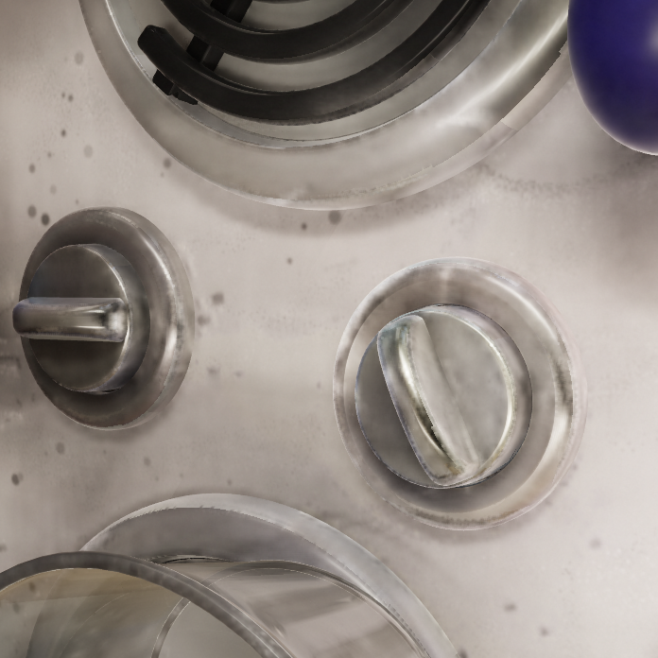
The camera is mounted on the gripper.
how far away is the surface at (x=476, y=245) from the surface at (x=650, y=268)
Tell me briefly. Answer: Straight line: 34 mm.
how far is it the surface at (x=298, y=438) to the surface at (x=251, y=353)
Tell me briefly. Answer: Around 22 mm.
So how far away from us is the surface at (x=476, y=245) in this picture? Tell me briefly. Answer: 196 mm or so.
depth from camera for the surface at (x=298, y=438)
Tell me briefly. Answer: 221 mm, roughly.
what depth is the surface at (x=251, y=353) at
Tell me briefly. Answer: Close to 226 mm.
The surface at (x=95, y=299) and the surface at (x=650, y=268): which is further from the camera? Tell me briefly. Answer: The surface at (x=95, y=299), I'd say.
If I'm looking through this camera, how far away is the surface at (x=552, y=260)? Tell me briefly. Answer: About 188 mm.
